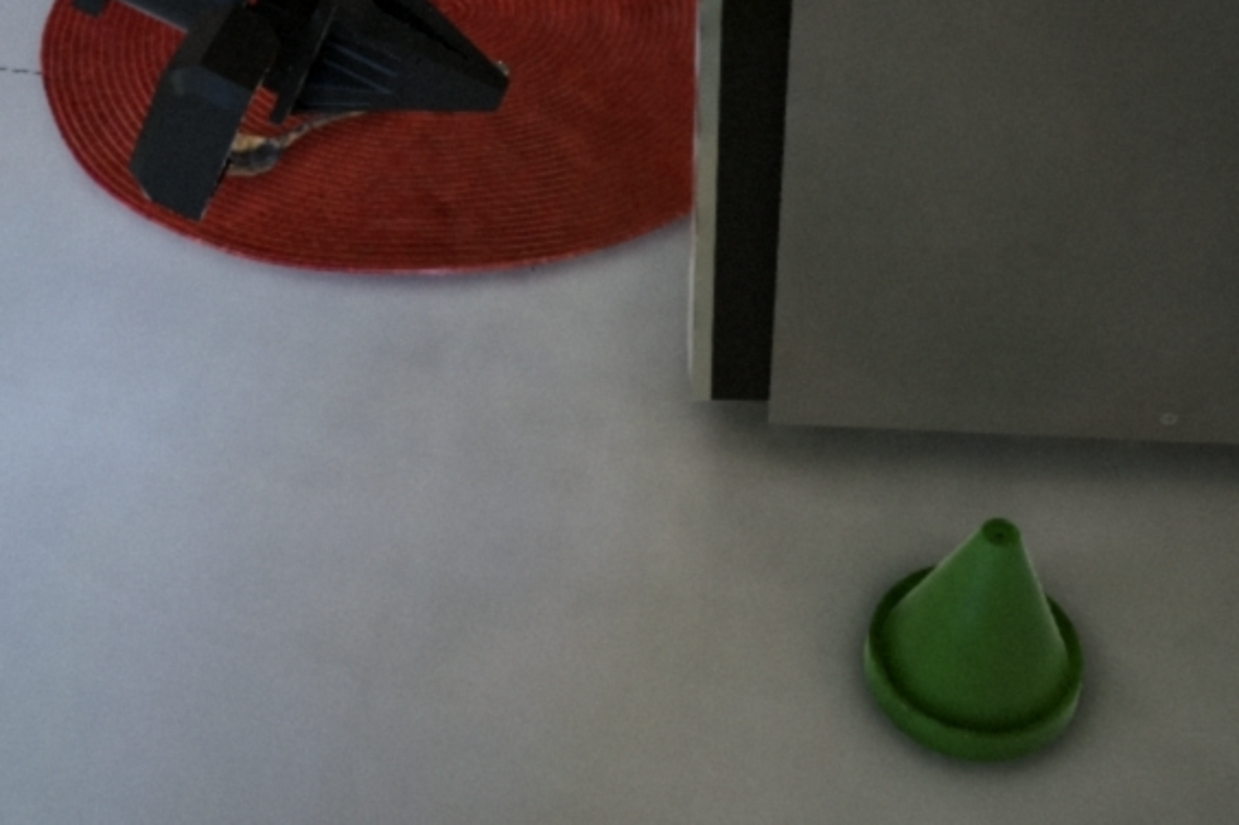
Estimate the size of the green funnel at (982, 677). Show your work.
Real size ≈ 6.8 cm
Endpoints: (920, 568), (1026, 754)
Size in pixels = √((1026 − 920)² + (754 − 568)²) = 214 px
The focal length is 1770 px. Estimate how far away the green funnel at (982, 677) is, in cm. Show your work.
Distance = focal length × real size / size in pixels = 1770 × 6.8 / 214 = 56.2 cm
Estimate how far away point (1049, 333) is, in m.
0.577
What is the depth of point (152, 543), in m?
0.609
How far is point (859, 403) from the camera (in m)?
0.606
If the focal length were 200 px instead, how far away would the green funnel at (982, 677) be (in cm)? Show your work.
Distance = focal length × real size / size in pixels = 200 × 6.8 / 214 = 6.4 cm
